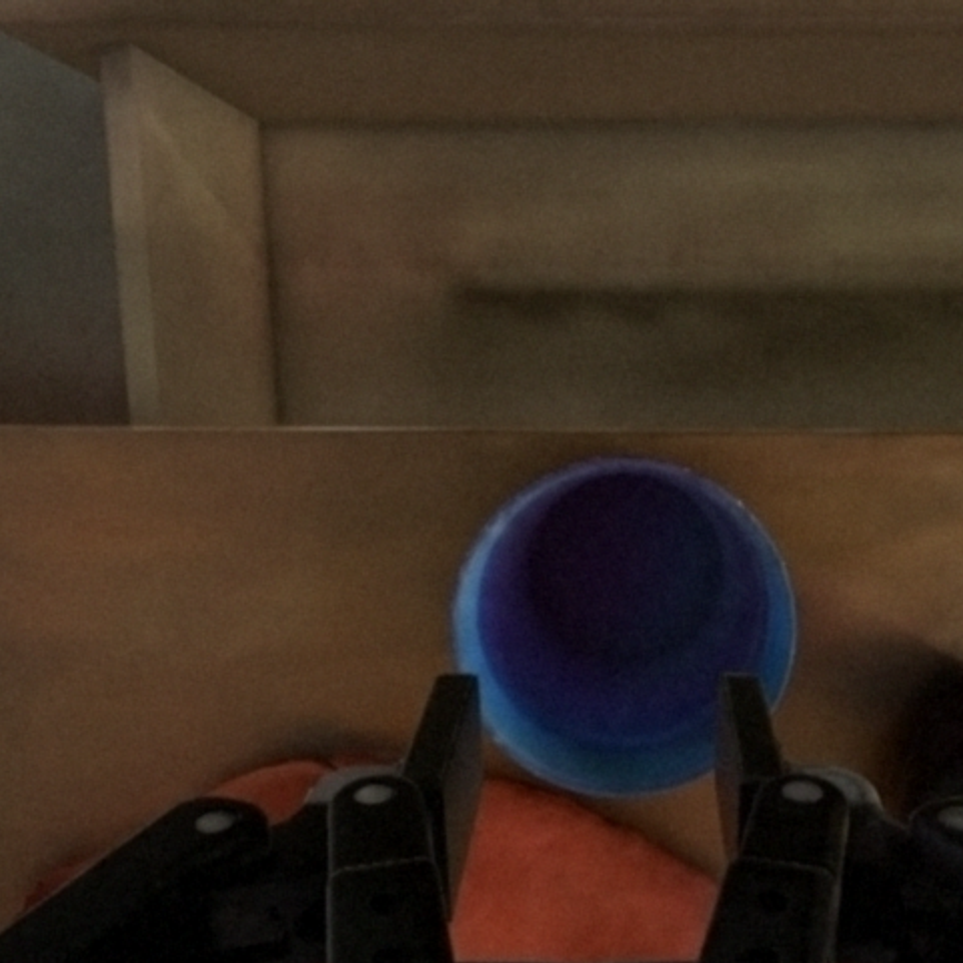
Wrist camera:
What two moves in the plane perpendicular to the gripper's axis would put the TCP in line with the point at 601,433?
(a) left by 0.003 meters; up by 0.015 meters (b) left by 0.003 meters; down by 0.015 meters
(a)
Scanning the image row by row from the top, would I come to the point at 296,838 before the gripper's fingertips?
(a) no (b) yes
(a)
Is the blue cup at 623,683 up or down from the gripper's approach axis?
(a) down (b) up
(a)
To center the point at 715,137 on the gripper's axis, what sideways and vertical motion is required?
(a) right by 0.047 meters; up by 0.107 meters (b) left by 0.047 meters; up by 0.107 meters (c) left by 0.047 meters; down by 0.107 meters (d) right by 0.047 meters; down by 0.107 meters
(a)
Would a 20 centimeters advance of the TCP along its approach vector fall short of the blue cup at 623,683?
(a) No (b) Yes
(a)
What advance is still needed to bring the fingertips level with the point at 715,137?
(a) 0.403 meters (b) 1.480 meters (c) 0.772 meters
(a)
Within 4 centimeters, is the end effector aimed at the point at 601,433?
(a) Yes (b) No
(a)
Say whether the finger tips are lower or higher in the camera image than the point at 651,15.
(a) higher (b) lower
(b)
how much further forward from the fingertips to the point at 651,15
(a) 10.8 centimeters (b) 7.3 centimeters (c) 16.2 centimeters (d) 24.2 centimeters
(d)
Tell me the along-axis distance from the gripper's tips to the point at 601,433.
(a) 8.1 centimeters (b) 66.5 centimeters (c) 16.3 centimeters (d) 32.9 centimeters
(c)
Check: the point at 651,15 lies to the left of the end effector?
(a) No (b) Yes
(a)
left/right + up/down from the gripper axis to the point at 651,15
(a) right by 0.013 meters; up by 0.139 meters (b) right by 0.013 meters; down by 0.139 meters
(a)
